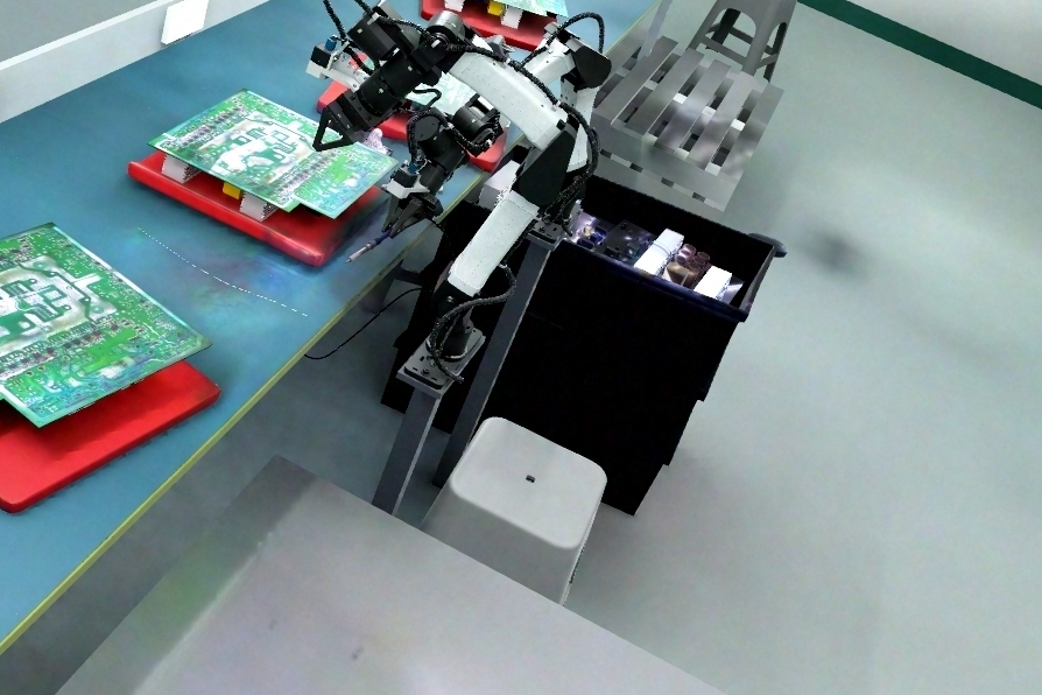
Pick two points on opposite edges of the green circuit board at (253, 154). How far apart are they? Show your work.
Actual size ≈ 34.6 cm
Endpoints: (184, 122), (354, 202)
Size in pixels = sqrt((354 - 184)^2 + (202 - 122)^2) = 188 px
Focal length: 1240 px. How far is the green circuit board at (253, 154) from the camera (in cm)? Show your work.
Depth = focal length * actual size / size in pixels = 1240 * 34.6 / 188 = 228.2 cm
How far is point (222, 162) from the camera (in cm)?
216.5
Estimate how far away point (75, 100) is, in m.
2.368
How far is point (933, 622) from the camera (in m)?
3.163
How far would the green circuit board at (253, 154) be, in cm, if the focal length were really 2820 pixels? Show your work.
Depth = focal length * actual size / size in pixels = 2820 * 34.6 / 188 = 519.0 cm
